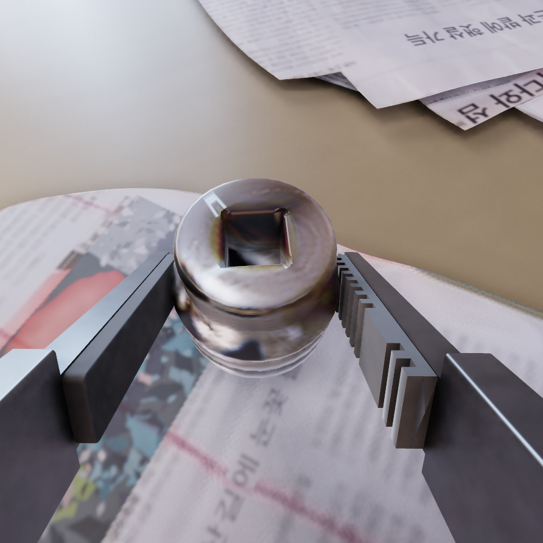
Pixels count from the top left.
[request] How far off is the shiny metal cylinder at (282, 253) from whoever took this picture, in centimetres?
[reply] 8.3 centimetres
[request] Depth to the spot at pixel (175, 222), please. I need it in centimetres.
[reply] 14.7 centimetres
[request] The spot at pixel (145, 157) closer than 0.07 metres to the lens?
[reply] No
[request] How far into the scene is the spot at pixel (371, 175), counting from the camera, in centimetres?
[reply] 17.2 centimetres
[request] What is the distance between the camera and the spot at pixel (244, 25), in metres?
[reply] 0.219 metres
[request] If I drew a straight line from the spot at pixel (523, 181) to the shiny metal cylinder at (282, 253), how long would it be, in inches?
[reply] 6.0 inches
